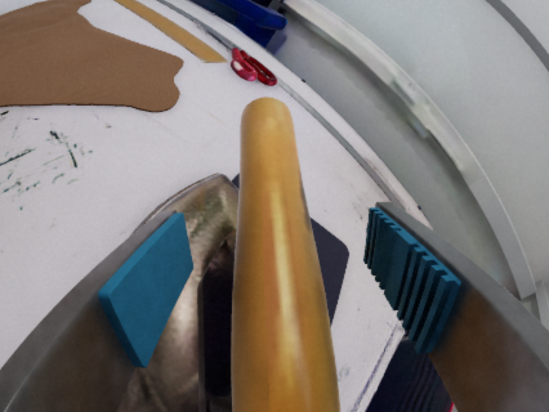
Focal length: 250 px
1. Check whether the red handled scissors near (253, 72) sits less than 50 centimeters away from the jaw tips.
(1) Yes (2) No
1
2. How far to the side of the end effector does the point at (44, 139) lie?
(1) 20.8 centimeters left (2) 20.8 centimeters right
1
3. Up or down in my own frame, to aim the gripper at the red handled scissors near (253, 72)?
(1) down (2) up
2
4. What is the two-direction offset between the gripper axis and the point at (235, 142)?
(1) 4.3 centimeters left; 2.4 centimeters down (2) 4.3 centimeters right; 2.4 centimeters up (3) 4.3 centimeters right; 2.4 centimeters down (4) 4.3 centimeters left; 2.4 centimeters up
4
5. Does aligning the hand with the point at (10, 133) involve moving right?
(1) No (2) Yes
1
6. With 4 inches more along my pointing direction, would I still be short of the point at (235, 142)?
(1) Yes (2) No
1
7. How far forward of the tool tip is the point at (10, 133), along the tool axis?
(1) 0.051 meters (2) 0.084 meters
2
